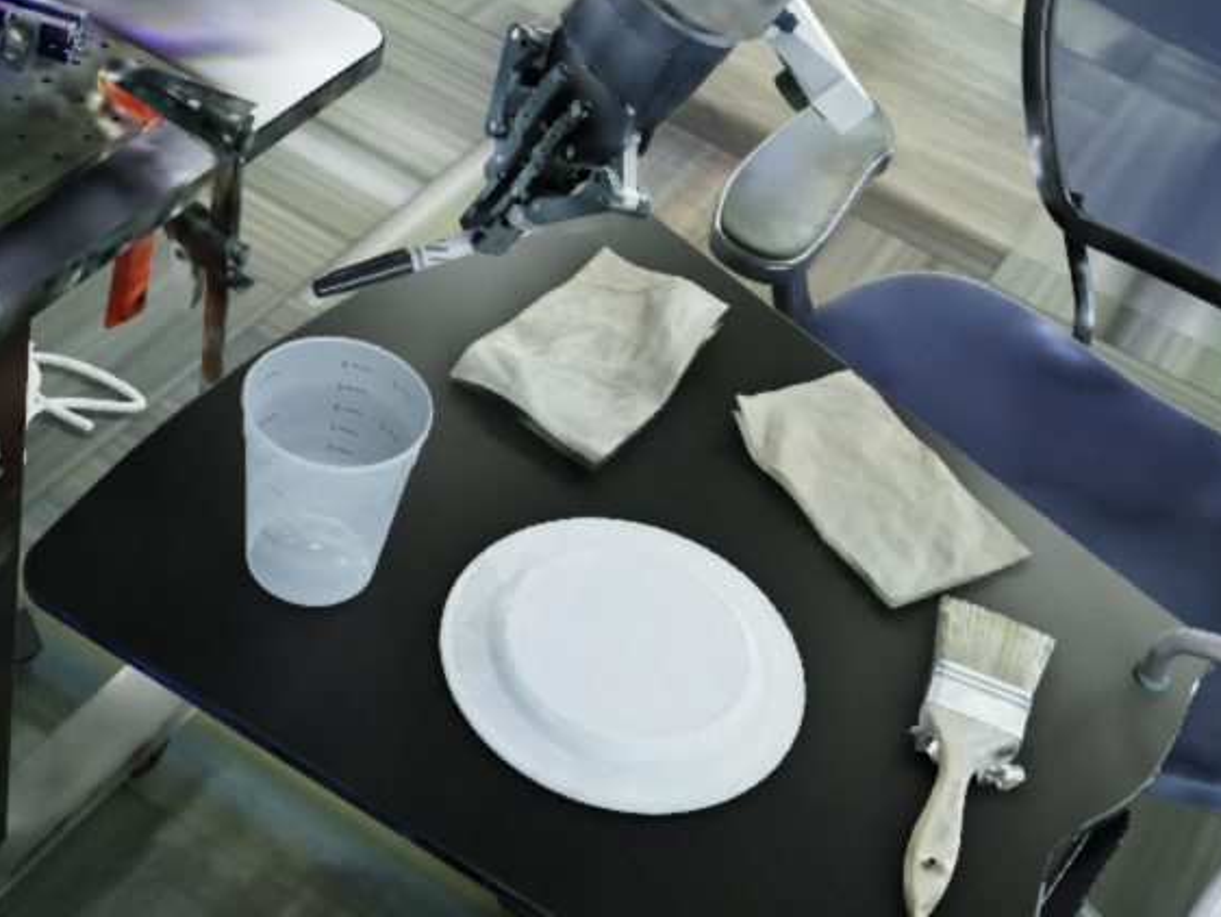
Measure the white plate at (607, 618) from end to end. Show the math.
Real span ≈ 18.9 cm
Opposite edges: (443, 666), (801, 666)
Span in the image = 801 - 443 = 358 px
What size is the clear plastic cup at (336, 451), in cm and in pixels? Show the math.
Real span ≈ 13.4 cm
Opposite edges: (336, 337), (336, 601)
Span in the image = 601 - 337 = 264 px
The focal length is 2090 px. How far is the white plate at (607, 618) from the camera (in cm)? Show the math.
Depth = focal length × real span / span in the image = 2090 × 18.9 / 358 = 110.3 cm
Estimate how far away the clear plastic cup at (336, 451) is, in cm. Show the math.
Depth = focal length × real span / span in the image = 2090 × 13.4 / 264 = 106.1 cm
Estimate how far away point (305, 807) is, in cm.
179.8
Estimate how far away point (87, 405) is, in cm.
209.5
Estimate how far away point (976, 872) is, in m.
1.02
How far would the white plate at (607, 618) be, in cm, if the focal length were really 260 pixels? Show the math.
Depth = focal length × real span / span in the image = 260 × 18.9 / 358 = 13.7 cm
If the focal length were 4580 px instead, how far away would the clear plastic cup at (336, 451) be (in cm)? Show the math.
Depth = focal length × real span / span in the image = 4580 × 13.4 / 264 = 232.5 cm
